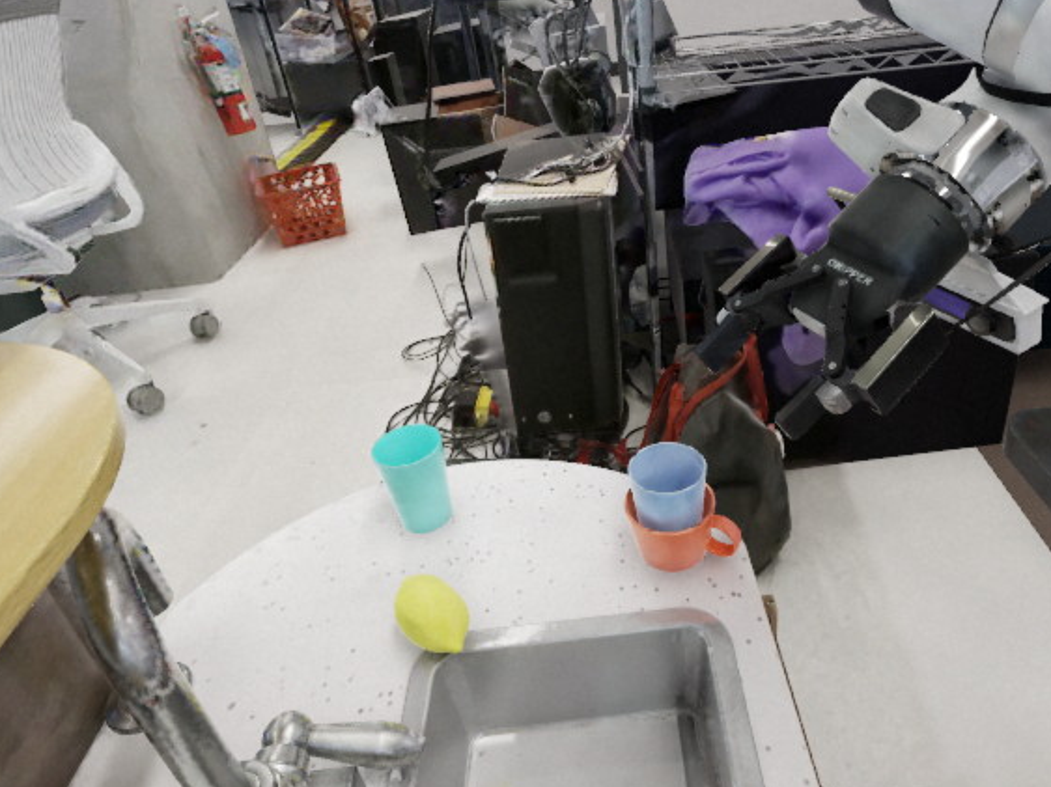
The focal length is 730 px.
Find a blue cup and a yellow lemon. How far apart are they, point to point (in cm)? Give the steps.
Blue cup: pixel (659, 489), depth ~ 48.8 cm
Yellow lemon: pixel (435, 610), depth ~ 41.9 cm
Gap in the image plane ~ 14.3 cm
Depth gap = 48.8 - 41.9 = 6.9 cm
Total distance = sqrt(gap in the image plane**2 + depth gap**2) = sqrt(14.3**2 + 6.9**2) = 15.9 cm
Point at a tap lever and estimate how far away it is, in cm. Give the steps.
Location: (333, 741)
Edges: (261, 737), (421, 755)
Size in pixels = sqrt((421 - 261)**2 + (755 - 737)**2) = 161 px
Physical size ~ 7.5 cm
Distance = focal length * physical size / size in pixels = 730 * 7.5 / 161 = 34.0 cm
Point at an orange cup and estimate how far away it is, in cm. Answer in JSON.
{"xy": [667, 558], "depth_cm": 45.8}
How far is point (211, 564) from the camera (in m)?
1.301
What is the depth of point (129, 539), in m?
0.304
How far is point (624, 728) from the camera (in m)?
0.450
